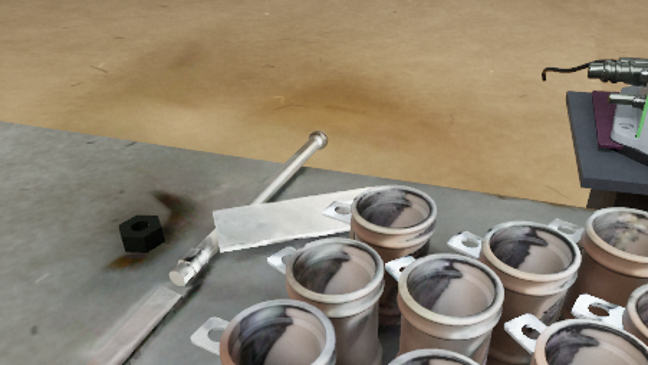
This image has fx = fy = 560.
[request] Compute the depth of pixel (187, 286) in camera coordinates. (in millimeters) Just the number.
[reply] 436
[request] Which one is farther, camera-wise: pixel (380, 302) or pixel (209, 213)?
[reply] pixel (209, 213)
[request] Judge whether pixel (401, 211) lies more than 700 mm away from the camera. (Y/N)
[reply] N
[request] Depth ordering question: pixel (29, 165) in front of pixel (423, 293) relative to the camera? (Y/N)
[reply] N
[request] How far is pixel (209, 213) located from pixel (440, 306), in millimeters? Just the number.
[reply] 262
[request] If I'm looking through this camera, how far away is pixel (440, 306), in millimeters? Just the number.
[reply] 340
